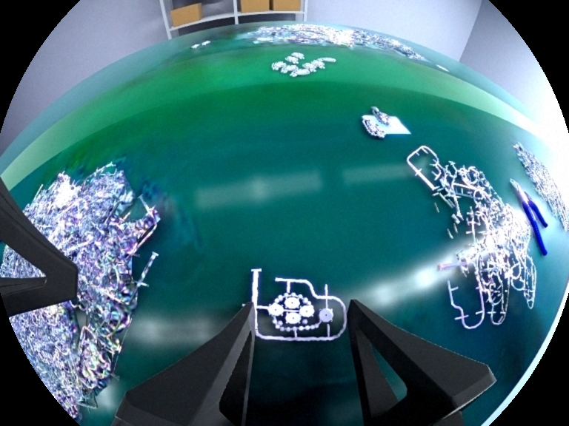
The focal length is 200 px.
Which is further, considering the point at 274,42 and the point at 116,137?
the point at 274,42

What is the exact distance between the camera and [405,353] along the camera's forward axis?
43 millimetres

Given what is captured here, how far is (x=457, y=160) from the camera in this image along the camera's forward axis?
17.2 centimetres

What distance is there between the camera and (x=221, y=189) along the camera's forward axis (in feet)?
0.467

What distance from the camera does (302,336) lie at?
98 millimetres

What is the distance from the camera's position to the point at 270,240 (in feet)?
0.409

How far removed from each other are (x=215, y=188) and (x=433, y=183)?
188mm

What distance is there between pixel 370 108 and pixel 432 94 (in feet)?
0.653

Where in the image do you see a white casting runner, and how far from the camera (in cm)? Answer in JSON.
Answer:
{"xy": [255, 287], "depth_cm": 10.5}

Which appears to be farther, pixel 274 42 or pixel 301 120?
pixel 274 42

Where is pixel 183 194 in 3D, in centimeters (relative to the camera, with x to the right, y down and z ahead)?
(-7.6, -1.4, 14.0)

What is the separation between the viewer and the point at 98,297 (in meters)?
0.080

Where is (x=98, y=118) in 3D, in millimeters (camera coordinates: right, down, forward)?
(-310, -158, 213)

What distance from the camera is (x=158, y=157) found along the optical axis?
160mm

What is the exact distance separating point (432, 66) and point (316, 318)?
71.6 centimetres

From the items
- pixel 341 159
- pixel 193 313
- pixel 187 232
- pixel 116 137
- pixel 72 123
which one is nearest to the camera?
pixel 193 313

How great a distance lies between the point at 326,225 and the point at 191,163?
11.8 cm

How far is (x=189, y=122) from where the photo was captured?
7.22 inches
